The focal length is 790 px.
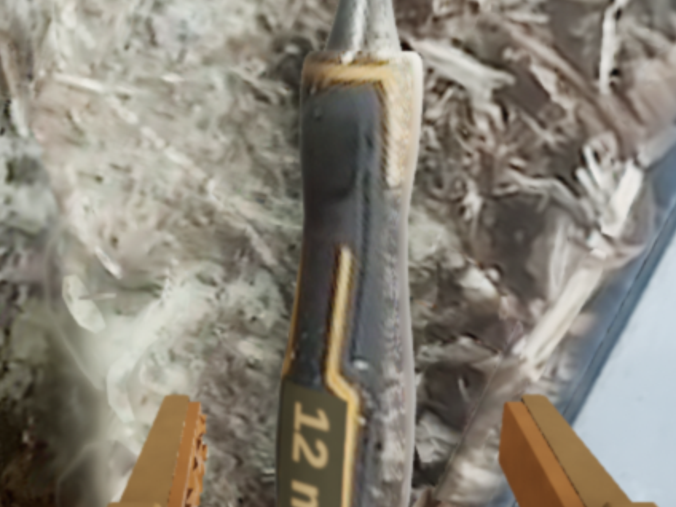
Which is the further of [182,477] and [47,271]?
[47,271]

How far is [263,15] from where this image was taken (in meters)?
0.176

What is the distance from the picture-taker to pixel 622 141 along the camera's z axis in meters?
0.178

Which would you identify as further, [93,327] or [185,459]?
[93,327]

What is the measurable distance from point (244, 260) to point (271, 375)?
3.0 centimetres

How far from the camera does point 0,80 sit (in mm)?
174

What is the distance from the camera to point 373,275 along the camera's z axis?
161 mm

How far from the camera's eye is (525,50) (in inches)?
6.96

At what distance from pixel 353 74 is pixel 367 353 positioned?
0.184 ft

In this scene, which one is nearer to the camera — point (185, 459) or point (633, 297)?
point (185, 459)

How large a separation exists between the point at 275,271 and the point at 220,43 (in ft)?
0.178

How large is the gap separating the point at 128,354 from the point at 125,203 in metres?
0.037

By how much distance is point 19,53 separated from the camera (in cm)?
17.3

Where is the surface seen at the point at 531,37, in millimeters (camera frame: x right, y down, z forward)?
(42, -47, 176)

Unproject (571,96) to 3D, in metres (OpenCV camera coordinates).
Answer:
(0.051, -0.034, 0.178)

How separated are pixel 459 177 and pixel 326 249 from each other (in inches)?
1.70

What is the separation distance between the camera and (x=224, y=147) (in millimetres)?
182

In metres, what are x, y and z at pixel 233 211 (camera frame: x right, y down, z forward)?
(-0.024, -0.010, 0.183)

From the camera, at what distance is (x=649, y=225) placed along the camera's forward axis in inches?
6.89

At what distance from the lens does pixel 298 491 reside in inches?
6.77

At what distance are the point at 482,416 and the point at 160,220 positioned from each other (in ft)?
0.292
